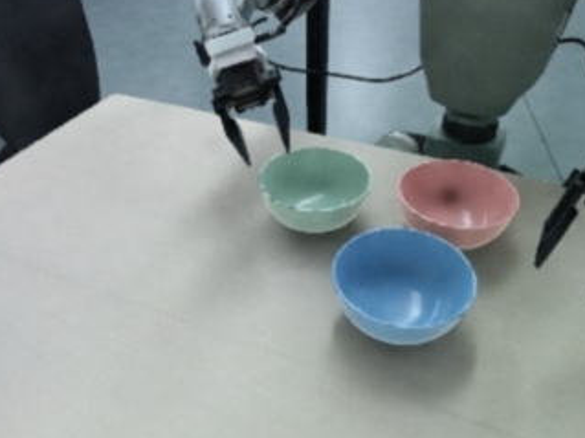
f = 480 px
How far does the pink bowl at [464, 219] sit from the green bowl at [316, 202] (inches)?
Approx. 7.2 in
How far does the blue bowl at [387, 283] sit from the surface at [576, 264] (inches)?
Approx. 8.6 in
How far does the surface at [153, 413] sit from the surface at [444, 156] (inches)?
Approx. 26.1 in
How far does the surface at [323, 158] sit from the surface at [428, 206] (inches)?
Approx. 5.7 in
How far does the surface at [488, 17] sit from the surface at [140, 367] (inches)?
Approx. 24.2 in
